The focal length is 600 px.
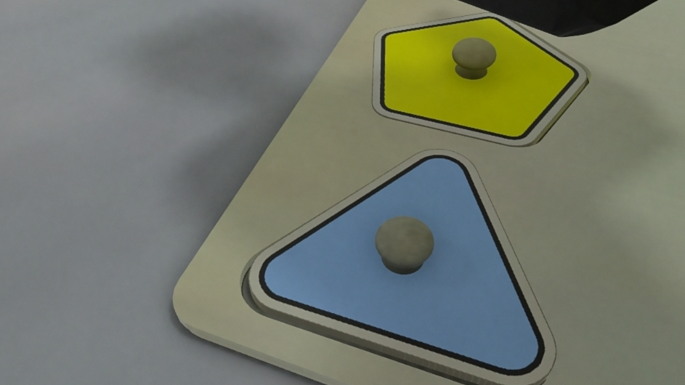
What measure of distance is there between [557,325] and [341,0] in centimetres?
15.1

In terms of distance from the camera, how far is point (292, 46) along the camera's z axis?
0.686ft

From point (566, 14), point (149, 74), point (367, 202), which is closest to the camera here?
point (566, 14)

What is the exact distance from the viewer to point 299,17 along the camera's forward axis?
22.2cm

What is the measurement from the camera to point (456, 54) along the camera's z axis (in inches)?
7.19

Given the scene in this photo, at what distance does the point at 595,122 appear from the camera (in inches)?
6.81

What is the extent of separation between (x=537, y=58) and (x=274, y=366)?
129 millimetres

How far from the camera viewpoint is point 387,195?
154mm

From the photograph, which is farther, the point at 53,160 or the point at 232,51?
the point at 232,51

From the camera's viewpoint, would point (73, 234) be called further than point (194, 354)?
Yes

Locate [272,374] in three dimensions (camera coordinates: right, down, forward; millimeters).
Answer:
(-15, 39, 128)

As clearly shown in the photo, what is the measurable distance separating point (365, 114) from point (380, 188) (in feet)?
0.099

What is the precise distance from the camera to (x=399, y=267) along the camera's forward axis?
137mm

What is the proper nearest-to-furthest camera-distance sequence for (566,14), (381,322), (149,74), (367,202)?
(566,14), (381,322), (367,202), (149,74)

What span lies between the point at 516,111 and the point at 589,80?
0.032m

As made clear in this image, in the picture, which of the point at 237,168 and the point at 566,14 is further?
the point at 237,168

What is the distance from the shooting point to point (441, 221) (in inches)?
5.84

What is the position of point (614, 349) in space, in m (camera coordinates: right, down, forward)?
(0.057, 0.033, 0.125)

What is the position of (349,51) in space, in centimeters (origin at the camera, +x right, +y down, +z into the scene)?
(0.2, -4.7, 19.8)

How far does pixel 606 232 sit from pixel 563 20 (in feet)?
0.267

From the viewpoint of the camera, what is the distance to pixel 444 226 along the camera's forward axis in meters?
0.147

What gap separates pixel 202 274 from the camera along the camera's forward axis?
0.455 feet
